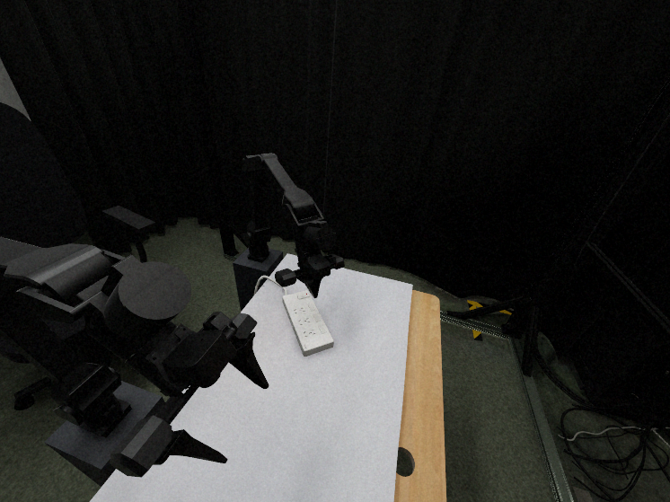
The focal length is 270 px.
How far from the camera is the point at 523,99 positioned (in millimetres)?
1274

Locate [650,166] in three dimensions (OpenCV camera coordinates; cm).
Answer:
(123.9, -33.2, 104.6)

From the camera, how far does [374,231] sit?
1981 millimetres

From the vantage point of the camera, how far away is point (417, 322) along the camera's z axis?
873 millimetres

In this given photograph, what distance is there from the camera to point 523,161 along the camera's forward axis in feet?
4.47

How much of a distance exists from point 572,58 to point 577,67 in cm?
5.7

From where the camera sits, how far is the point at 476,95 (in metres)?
1.38

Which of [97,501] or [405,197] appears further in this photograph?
[405,197]

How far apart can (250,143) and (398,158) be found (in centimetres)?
106.0

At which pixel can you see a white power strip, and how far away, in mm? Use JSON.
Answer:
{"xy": [308, 315], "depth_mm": 804}

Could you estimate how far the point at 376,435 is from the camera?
578mm

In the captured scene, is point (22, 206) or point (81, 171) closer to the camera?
point (22, 206)

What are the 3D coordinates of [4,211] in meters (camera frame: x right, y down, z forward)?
(-1.211, -0.146, 1.001)

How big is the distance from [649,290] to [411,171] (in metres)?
1.24

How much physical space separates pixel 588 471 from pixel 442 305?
974mm

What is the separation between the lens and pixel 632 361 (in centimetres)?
116.3

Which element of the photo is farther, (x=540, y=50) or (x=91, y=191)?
(x=91, y=191)

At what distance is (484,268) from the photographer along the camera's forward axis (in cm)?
178.9
